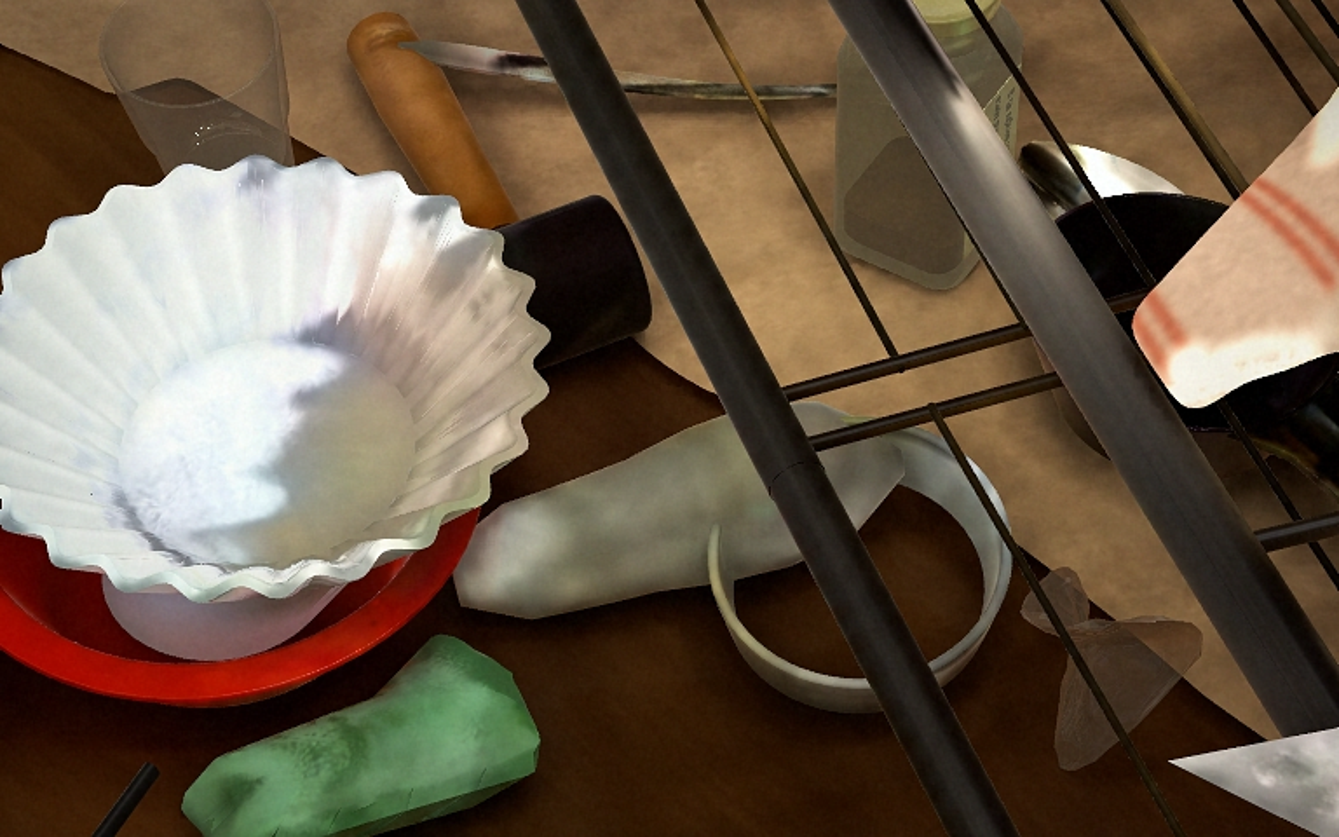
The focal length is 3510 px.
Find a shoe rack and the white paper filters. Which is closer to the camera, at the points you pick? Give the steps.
Shoe rack: at (1123, 377), depth ≈ 59.4 cm
White paper filters: at (304, 414), depth ≈ 96.0 cm
Comparison: 59.4 < 96.0
Answer: shoe rack
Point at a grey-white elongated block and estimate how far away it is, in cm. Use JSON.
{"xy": [530, 555], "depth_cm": 94.2}
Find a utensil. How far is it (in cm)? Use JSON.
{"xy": [532, 63], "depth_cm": 107.9}
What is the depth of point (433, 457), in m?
0.938
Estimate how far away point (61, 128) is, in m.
1.094
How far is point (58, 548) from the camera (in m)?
0.889
